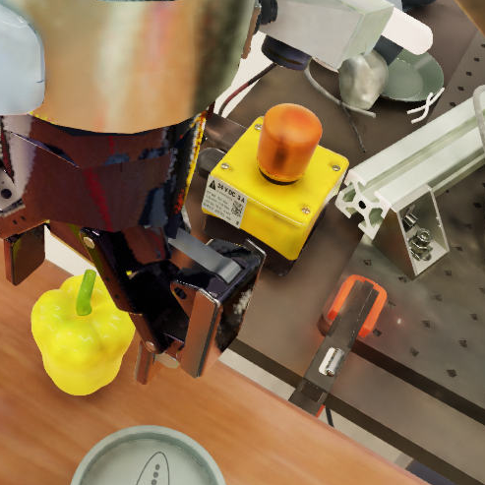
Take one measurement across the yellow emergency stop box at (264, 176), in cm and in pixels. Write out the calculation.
True span ≈ 7.6 cm
Opposite edges: (227, 153), (324, 213)
Span in the image = √((324 − 227)² + (213 − 153)²) = 114 px
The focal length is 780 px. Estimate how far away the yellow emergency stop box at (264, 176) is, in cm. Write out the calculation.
Distance from the camera = focal length × true span ÷ span in the image = 780 × 7.6 ÷ 114 = 52.0 cm
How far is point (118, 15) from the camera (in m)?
0.189
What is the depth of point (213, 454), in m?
0.390
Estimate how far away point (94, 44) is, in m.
0.195
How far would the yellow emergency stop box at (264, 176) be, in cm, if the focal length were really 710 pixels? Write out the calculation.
Distance from the camera = focal length × true span ÷ span in the image = 710 × 7.6 ÷ 114 = 47.3 cm
